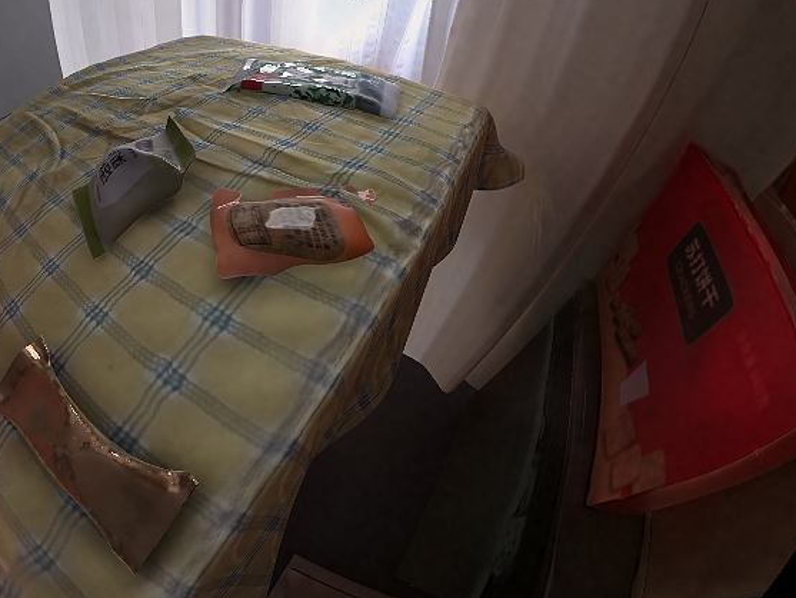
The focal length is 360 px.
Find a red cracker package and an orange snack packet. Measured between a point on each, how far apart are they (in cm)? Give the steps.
Red cracker package: pixel (693, 325), depth: about 20.7 cm
Orange snack packet: pixel (287, 235), depth: about 14.8 cm
Offset across the image: about 32.1 cm
Depth offset = 20.7 - 14.8 = 5.9 cm
Distance = sqrt(offset across the image^2 + depth offset^2) = sqrt(32.1^2 + 5.9^2) = 32.6 cm
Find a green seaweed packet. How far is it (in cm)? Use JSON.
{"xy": [379, 99], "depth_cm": 26.8}
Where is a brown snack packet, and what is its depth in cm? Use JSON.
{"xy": [106, 479], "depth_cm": 7.2}
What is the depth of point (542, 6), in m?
0.265
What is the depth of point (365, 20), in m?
0.511
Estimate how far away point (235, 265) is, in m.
0.140
